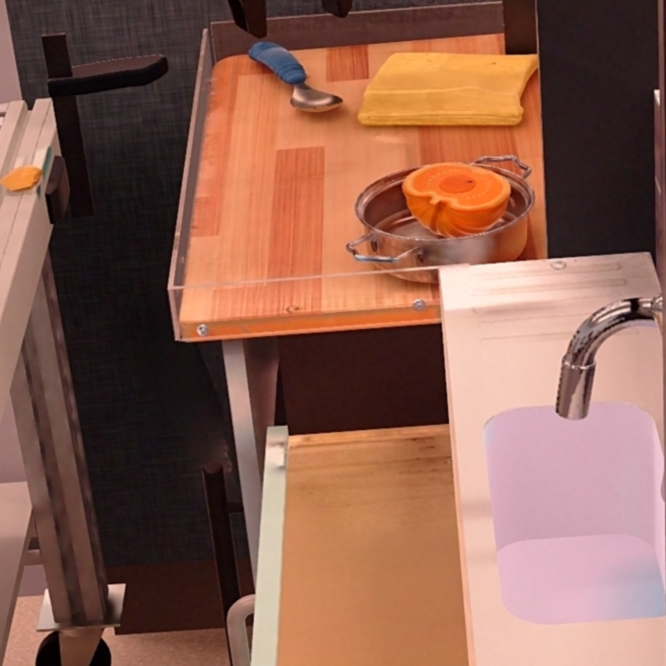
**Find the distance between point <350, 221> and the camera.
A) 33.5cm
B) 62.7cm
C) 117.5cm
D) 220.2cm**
C)

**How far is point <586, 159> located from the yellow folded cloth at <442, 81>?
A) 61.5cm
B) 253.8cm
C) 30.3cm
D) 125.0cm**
C)

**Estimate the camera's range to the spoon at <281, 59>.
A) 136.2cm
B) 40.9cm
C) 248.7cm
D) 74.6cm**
A)

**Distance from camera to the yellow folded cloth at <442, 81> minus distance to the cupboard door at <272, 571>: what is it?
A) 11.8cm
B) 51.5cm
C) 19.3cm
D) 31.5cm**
D)

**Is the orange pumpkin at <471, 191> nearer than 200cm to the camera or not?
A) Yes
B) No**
A)

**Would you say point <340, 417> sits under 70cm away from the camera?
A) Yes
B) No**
B)

